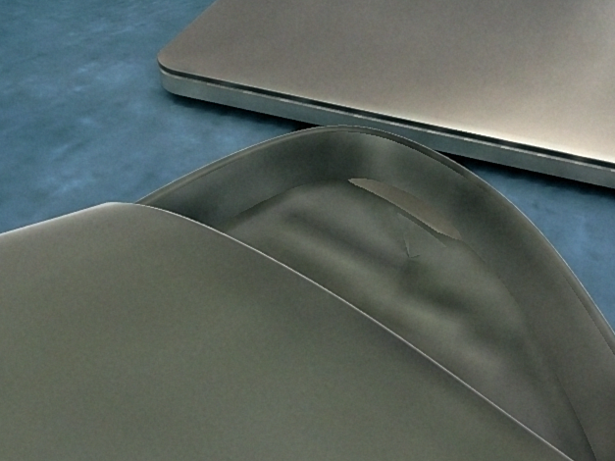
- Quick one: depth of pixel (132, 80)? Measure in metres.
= 0.160
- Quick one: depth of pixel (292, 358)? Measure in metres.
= 0.039
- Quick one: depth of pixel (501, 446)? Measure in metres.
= 0.040
